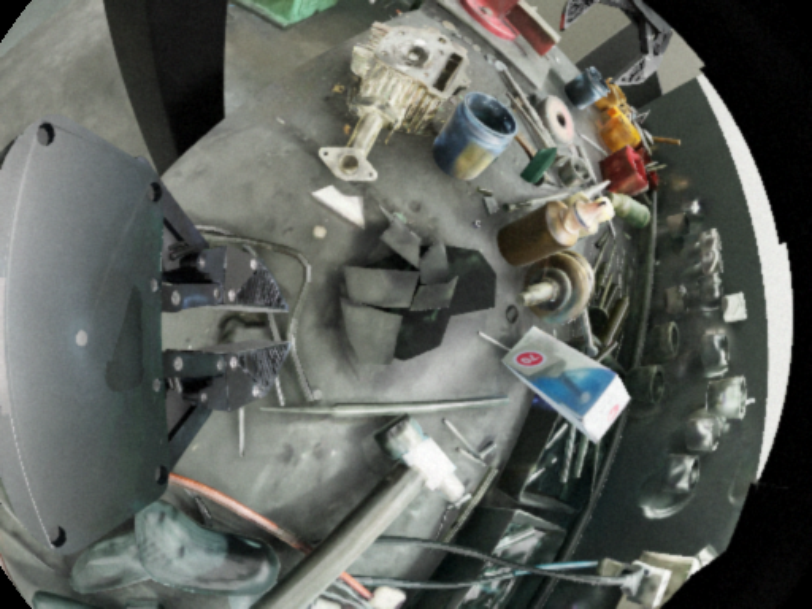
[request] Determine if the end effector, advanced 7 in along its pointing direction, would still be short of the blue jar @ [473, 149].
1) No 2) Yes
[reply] 1
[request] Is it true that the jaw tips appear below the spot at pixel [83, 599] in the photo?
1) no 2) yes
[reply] 1
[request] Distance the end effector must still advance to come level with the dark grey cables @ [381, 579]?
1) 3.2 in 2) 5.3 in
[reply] 1
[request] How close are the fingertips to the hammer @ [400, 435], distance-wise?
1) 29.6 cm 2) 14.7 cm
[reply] 2
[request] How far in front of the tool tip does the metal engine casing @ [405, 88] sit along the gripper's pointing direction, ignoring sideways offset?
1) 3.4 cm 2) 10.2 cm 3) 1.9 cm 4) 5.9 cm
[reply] 2
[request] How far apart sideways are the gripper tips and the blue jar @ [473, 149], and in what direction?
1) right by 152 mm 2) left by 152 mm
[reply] 1
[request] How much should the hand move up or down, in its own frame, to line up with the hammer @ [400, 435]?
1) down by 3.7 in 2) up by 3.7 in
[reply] 1
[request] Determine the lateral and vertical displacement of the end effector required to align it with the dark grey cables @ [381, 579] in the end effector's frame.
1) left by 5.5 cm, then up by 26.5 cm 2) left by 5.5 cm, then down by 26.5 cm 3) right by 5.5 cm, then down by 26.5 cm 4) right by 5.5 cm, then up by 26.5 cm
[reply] 3
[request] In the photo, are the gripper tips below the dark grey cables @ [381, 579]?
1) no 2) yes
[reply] 1
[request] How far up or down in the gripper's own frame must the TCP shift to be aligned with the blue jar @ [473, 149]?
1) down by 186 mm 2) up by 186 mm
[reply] 2
